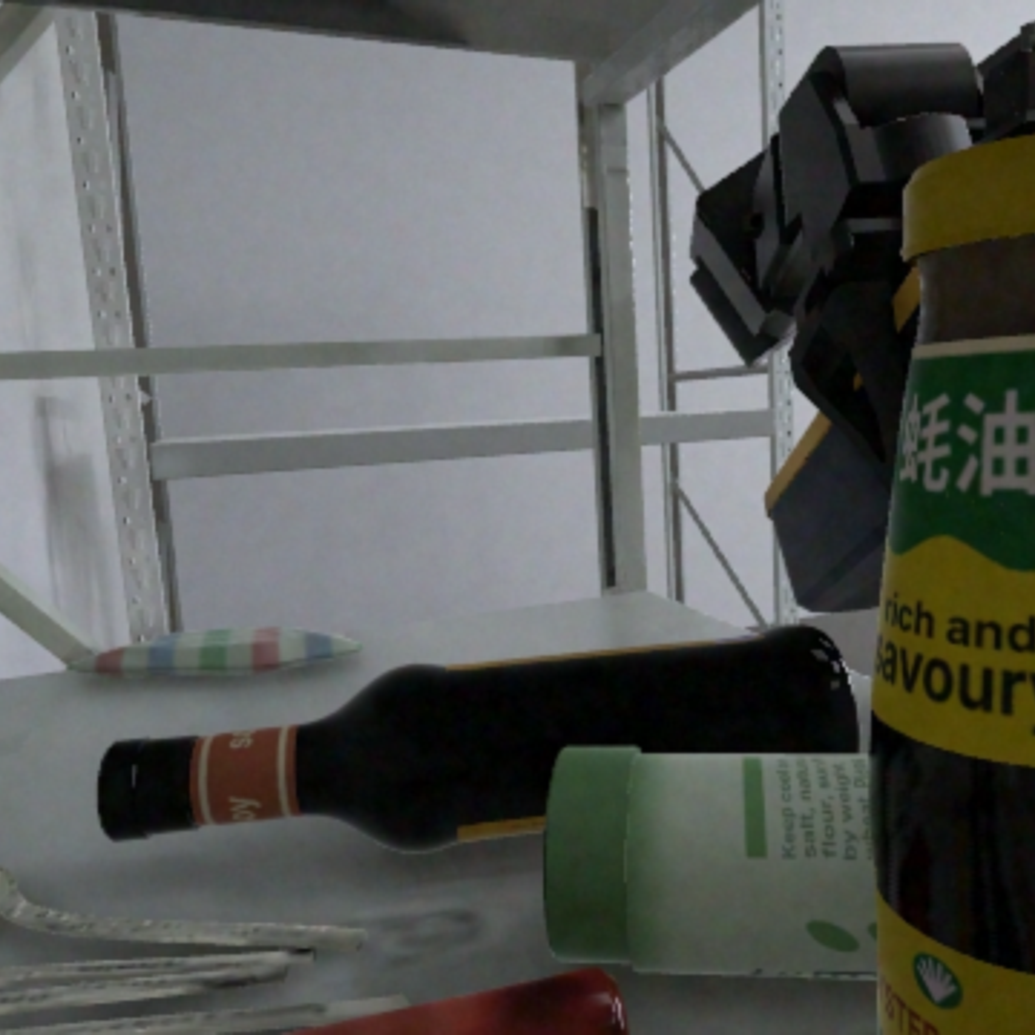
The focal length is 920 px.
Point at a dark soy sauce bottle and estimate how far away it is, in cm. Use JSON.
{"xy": [366, 754], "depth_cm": 28.8}
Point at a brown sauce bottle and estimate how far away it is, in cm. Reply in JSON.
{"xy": [1027, 700], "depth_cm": 13.1}
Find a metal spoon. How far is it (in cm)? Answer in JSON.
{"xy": [130, 990], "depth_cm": 23.2}
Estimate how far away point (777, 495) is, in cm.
50.0
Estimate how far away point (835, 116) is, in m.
0.376
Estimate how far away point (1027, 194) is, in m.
0.127
